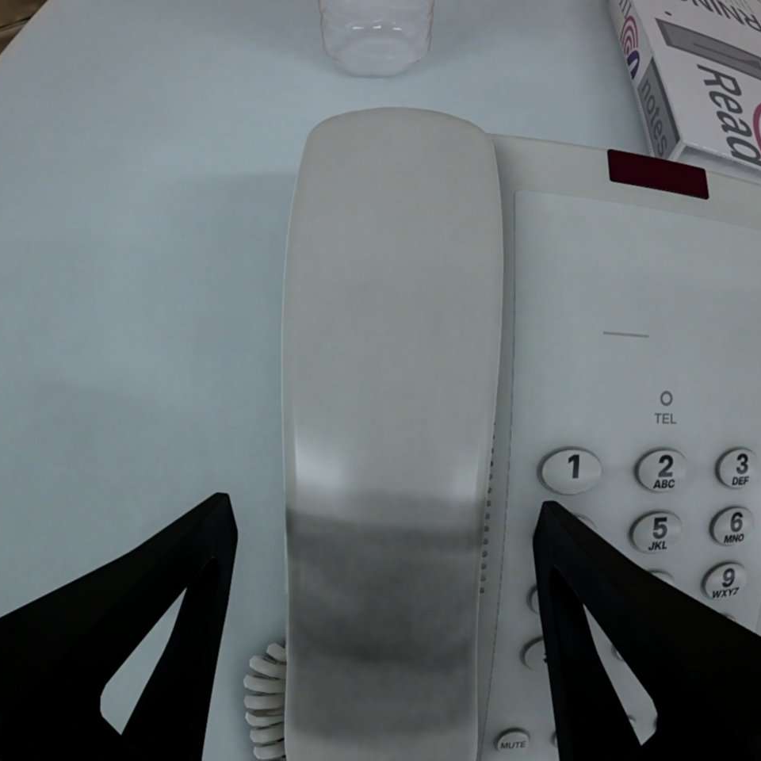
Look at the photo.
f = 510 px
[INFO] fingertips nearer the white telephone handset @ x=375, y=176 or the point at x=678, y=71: The white telephone handset @ x=375, y=176.
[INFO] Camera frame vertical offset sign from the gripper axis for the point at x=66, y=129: Up.
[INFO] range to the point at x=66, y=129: 23.5 cm.
